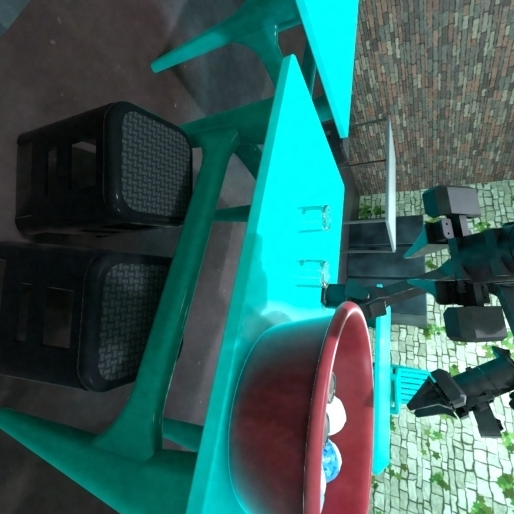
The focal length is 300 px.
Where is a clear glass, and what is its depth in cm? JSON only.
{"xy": [302, 272], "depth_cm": 67.2}
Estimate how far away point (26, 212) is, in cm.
86.1
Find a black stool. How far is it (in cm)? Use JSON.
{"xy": [110, 304], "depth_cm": 60.4}
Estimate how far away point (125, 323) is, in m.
0.63
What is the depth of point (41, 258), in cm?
67.6
